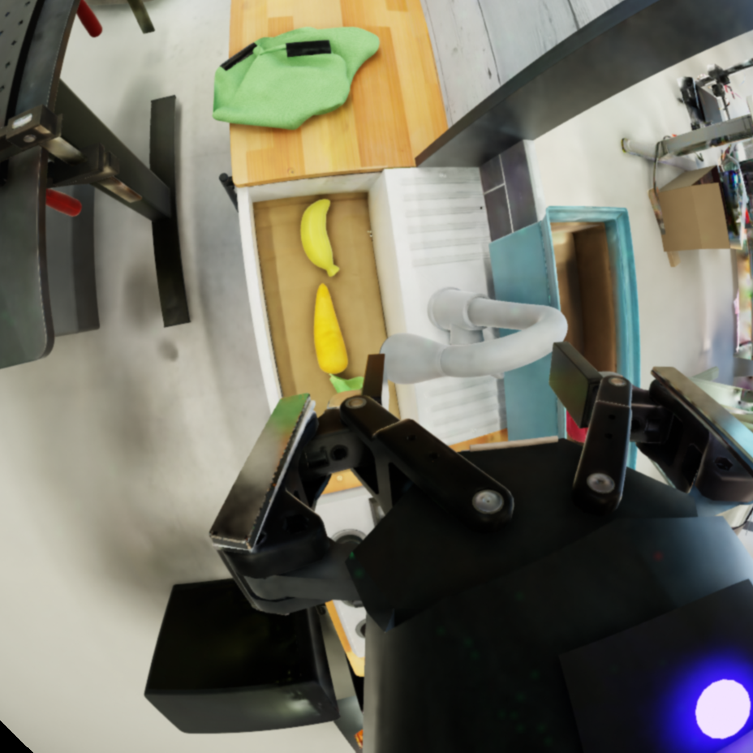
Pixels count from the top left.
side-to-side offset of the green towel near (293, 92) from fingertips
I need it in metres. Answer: 0.140 m to the left
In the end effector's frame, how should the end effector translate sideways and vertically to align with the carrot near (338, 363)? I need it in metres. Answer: 0.101 m to the left, 0.120 m down
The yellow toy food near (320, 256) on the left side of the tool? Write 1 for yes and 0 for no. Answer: 1
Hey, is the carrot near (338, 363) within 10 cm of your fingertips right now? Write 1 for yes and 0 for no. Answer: 0
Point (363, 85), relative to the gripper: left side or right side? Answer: left
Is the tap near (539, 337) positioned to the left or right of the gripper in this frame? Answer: right
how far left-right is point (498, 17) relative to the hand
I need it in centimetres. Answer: 6.2 cm to the right
